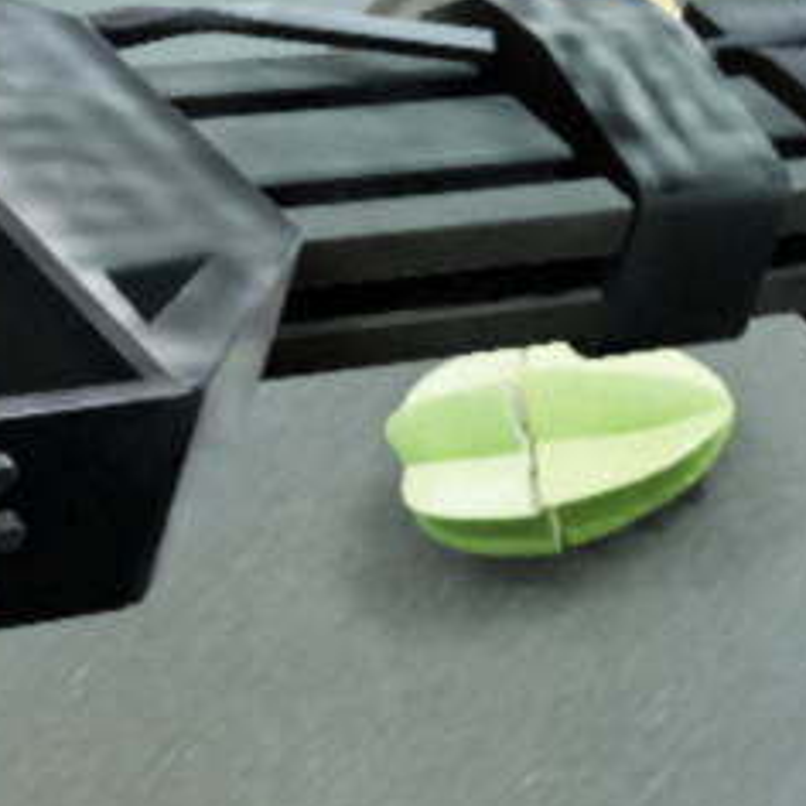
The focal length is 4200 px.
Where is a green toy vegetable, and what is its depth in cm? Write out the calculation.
Pixel: (582, 425)
Endpoints: (536, 449), (733, 411)
Apparent size = √((733 - 536)² + (449 - 411)²) = 201 px
Actual size ≈ 4.6 cm
Depth = focal length · actual size / apparent size = 4200 · 4.6 / 201 = 96.1 cm
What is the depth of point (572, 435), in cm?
94.8
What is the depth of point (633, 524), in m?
0.97
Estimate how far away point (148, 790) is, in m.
0.96
